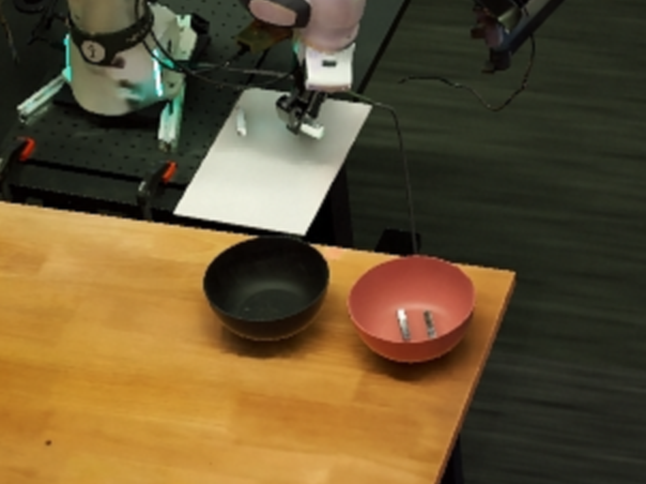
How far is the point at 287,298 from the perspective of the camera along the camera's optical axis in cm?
418.6

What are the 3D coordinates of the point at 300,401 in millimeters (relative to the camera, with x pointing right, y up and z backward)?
(-29, -209, -4036)

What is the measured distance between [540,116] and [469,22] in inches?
12.65

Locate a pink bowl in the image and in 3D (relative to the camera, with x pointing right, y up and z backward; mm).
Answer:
(368, 313), at (62, -96, -4126)

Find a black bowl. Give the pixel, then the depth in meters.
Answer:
(251,296), 4.195 meters

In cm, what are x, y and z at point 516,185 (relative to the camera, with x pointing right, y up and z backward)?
(34.4, 10.1, -545.9)

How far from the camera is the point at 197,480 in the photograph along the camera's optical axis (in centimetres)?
394.4

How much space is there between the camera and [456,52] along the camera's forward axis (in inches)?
226.93

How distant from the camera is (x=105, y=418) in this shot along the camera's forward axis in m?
4.05

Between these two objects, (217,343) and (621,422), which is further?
(621,422)

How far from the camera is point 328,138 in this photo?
14.704 ft

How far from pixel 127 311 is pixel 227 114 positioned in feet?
1.50

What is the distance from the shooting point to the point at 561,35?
5.77 metres

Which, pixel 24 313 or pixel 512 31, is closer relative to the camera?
pixel 512 31

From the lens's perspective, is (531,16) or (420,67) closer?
(531,16)

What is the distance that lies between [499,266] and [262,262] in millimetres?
1161

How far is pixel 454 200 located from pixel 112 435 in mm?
1546

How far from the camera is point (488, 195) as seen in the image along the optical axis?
17.863 feet

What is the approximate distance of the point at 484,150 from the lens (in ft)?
18.17
